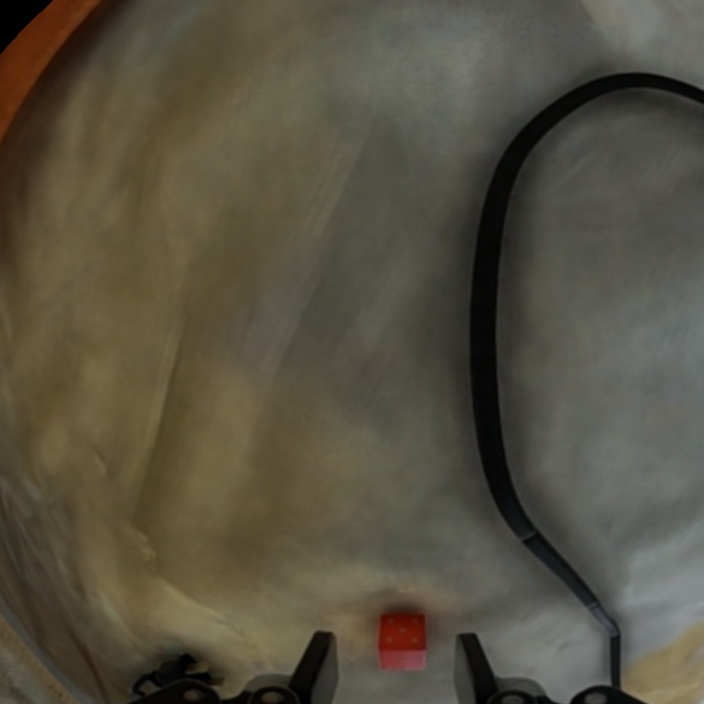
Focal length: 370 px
In the tool frame, what's the up-or-down component of the offset to the spot at pixel 130,673 from the tool axis? Answer in a sentence.
It's 2.9 inches down.
Aligning with the spot at pixel 358,609. Lateral correction? Vertical correction? Answer in a sentence.
Go 0.5 inches left and 0.6 inches up.
Project the fingertip-to-spot at pixel 130,673 vector onto the approach axis: how long is it? Answer in a sentence.
That'd be 1.6 inches.
Still short of the spot at pixel 685,699 after the jaws advance 5.8 inches straight ahead? Reply YES or NO.
NO
what's the forward distance to the spot at pixel 358,609 from the fingertips along the tool axis
Tell me briefly.
Around 0.4 inches to go.
Sideways and up-down adjustment to point the claw at the spot at pixel 685,699? Answer in a sentence.
Translate 9.0 inches right and 5.7 inches down.
Find the left/right offset of the spot at pixel 130,673 relative to the tips of the gripper. Tell me briefly.
6.5 inches left or so.
